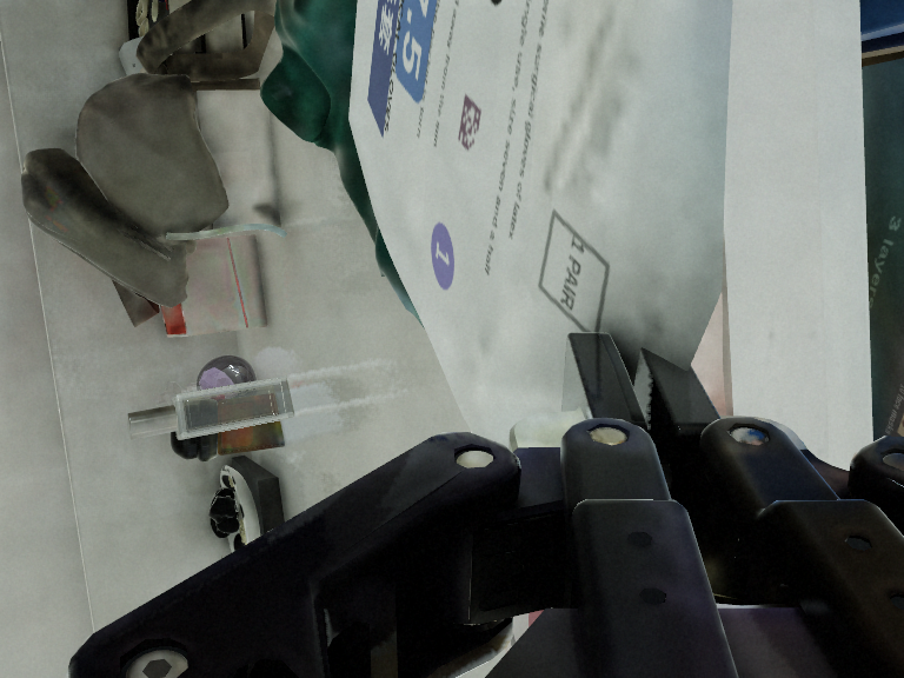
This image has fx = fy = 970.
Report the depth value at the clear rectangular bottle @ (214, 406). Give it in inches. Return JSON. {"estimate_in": 27.4}
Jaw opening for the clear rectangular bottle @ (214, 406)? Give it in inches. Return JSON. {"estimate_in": 1.3}
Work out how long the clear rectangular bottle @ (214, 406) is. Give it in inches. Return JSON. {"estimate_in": 3.3}
